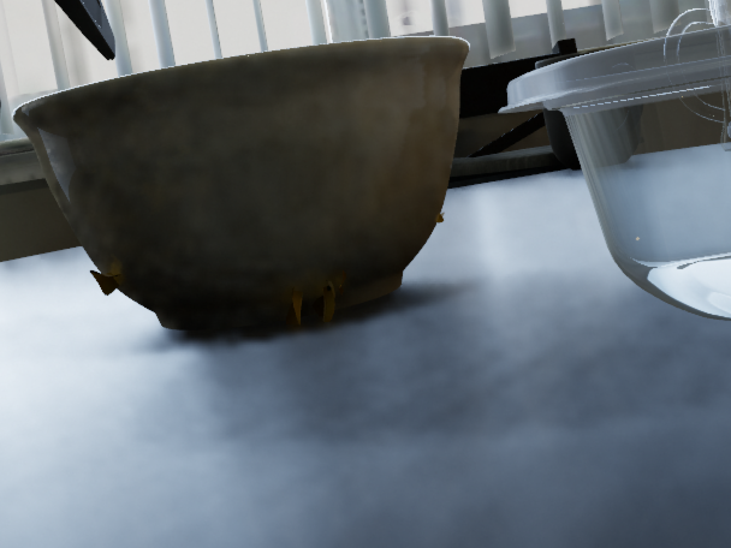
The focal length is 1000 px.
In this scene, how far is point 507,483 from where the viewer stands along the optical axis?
14.5 cm

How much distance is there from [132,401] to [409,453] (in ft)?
0.317

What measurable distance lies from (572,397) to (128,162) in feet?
0.539

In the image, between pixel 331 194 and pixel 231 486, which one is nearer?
pixel 231 486

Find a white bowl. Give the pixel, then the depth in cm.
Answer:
[155,191], 29.6 cm

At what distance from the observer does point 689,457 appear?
144mm

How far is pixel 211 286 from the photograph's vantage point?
0.311 meters

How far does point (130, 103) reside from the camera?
28.6 centimetres

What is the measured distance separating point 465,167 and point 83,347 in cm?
68.8

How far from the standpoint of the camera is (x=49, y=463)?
19.6cm

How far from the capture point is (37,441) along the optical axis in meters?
0.215

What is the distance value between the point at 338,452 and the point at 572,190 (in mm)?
559

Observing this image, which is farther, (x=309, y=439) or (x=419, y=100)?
(x=419, y=100)

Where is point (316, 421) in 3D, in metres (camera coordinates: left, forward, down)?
(0.010, 0.196, 0.029)

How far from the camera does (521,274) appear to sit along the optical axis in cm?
34.5

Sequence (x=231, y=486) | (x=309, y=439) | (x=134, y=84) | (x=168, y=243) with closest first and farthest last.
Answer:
(x=231, y=486) → (x=309, y=439) → (x=134, y=84) → (x=168, y=243)

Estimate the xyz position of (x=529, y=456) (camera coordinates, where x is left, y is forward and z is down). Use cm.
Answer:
(-2.5, 15.5, 2.8)

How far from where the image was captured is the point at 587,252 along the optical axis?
1.222 feet
